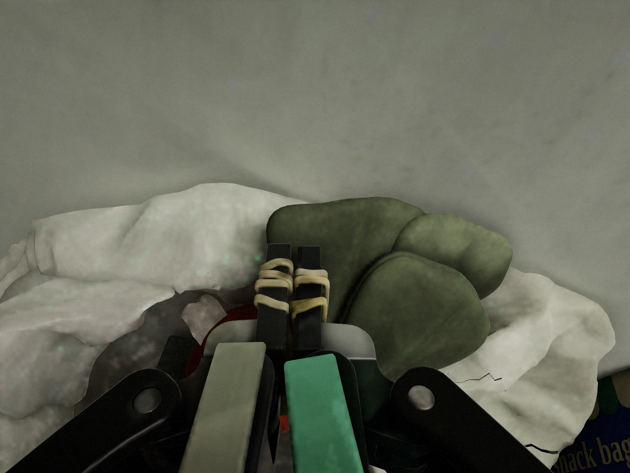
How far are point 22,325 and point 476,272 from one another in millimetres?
166

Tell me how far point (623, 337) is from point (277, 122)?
0.224 meters

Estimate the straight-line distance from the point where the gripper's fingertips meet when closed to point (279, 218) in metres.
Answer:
0.018

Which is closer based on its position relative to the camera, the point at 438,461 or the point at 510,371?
the point at 438,461

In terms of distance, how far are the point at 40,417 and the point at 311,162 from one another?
0.468 feet

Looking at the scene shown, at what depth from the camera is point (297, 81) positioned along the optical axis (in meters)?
0.129

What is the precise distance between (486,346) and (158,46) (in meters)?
0.183

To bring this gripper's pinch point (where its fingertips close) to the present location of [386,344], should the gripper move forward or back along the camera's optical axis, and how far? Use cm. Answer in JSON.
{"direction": "forward", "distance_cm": 1.8}

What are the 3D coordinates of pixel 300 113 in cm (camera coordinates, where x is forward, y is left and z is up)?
(13.8, 0.5, 4.4)

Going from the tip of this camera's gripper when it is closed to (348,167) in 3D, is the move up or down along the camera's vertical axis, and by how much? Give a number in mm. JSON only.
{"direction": "up", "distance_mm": 37}

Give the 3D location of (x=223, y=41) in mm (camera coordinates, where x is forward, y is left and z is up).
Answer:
(123, 29, 62)

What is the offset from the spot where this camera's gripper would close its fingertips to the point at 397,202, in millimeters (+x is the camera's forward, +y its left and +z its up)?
(17, -36, 22)

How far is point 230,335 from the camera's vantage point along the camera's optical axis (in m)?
0.093

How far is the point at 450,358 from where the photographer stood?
15.3 cm

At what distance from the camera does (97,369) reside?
30.8cm

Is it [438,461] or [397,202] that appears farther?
[397,202]

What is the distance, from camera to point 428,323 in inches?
5.37

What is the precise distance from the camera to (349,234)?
136 mm

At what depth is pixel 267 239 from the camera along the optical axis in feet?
0.431

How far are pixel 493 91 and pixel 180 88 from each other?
0.105 meters

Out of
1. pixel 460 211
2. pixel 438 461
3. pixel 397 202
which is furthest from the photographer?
pixel 460 211

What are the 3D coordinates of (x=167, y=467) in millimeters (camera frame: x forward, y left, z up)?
(82, 31, -49)

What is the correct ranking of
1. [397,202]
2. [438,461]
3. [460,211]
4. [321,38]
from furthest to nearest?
[460,211] > [397,202] > [321,38] > [438,461]

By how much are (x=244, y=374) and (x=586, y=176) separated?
0.461 ft

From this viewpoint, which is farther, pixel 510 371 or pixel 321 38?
pixel 510 371

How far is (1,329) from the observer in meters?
0.123

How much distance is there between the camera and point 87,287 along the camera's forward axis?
149mm
